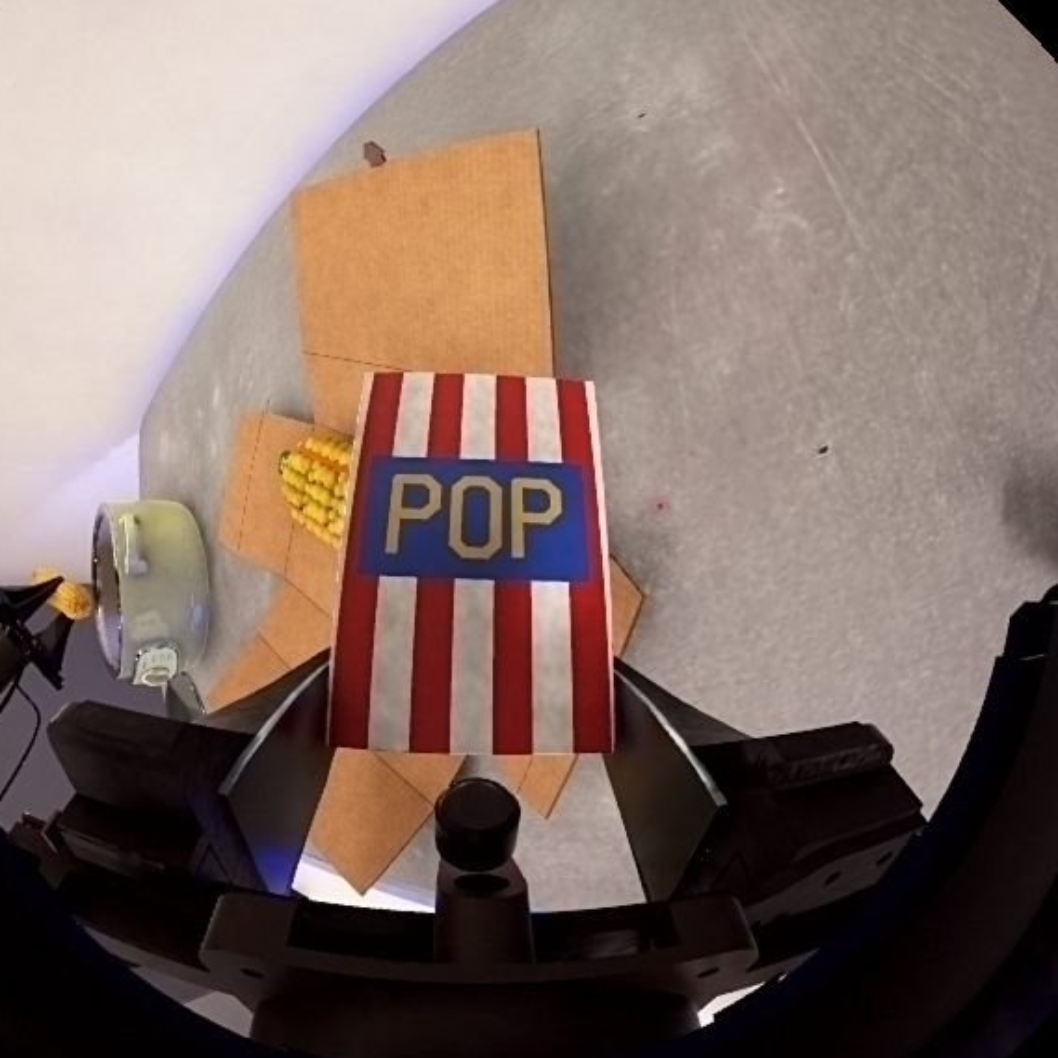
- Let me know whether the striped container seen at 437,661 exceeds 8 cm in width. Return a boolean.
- false
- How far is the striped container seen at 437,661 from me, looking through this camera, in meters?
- about 0.11 m
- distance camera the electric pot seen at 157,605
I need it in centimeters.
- about 52 cm
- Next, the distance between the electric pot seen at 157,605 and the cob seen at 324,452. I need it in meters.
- about 0.37 m
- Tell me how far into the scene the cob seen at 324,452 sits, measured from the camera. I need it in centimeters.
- about 35 cm
